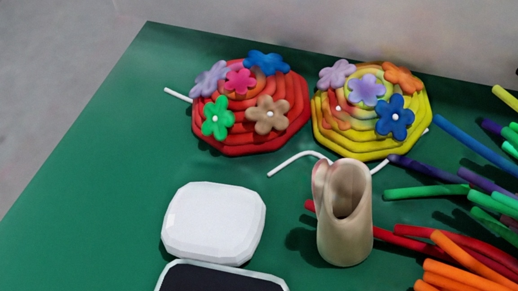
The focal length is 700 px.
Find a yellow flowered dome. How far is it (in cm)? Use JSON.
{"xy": [379, 106], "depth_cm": 43.7}
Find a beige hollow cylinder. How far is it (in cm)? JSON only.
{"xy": [334, 200], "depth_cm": 39.2}
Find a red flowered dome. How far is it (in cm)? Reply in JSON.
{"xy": [262, 90], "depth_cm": 46.2}
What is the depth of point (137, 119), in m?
0.49
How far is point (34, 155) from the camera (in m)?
1.40
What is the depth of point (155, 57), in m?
0.53
